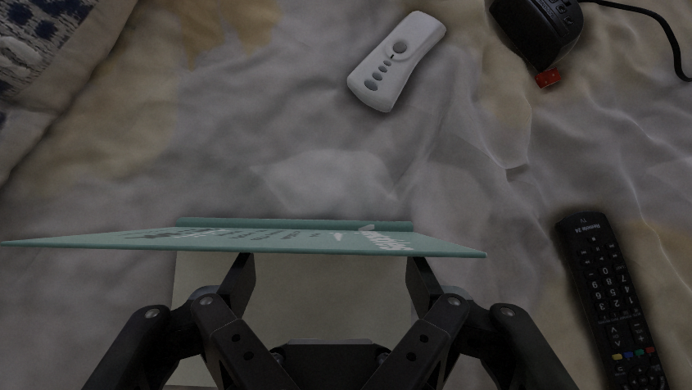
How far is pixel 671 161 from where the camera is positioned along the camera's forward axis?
340mm

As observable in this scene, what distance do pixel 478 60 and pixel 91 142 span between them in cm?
44.2

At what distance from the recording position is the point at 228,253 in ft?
0.95

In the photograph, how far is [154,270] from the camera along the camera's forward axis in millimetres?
306

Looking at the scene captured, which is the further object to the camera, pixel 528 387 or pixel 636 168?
pixel 636 168

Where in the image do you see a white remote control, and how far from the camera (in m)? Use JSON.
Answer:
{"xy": [388, 69], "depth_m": 0.322}

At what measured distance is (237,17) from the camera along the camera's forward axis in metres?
0.35

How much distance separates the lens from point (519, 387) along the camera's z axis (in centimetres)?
9.9

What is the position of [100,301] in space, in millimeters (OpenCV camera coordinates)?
(-262, 113, 299)

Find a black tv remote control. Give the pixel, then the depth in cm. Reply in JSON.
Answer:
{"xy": [636, 359], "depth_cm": 29.5}

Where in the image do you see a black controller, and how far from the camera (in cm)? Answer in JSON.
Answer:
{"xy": [547, 25], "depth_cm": 32.3}

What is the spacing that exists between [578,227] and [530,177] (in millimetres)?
67

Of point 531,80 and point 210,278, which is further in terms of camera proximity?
point 531,80

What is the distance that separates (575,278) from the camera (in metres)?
0.31

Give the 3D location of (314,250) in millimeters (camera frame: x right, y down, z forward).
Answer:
(-16, 26, 140)

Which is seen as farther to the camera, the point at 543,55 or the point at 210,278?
the point at 543,55

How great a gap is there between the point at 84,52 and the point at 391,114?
1.130 feet

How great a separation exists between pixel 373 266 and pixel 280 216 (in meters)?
0.11

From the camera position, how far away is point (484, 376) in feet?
1.00

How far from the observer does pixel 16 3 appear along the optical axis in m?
0.25
